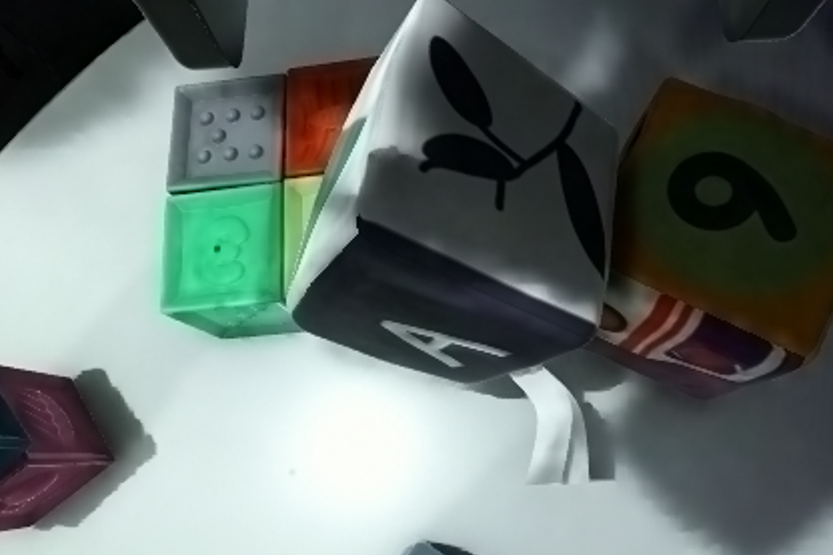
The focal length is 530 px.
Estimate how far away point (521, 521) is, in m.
0.234
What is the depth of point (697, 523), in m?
0.224
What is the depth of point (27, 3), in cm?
135.5
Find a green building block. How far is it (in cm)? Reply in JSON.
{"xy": [229, 251], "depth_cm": 22.6}
